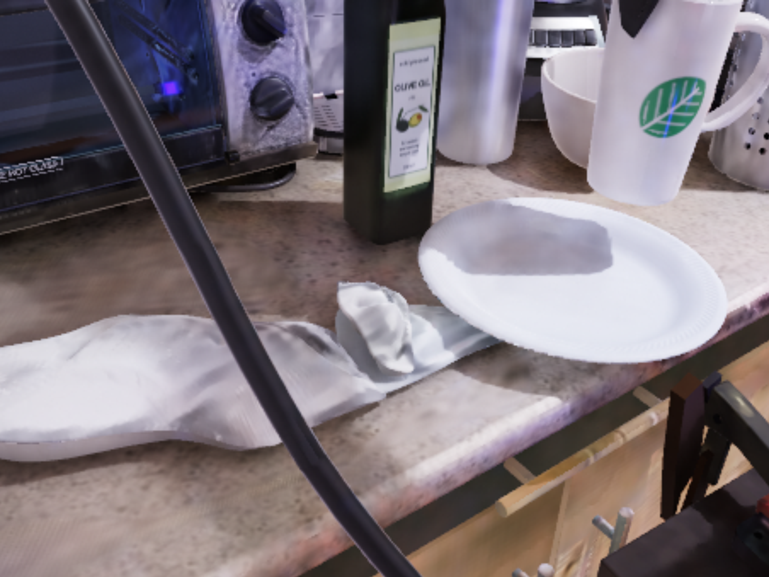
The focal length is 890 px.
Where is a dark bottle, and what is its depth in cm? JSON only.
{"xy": [387, 51], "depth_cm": 59.5}
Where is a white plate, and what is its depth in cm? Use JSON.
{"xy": [535, 245], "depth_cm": 69.2}
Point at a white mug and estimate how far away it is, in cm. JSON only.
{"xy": [660, 116], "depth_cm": 59.7}
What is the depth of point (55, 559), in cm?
42.7
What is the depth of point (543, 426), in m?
0.55
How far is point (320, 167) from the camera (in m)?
0.79
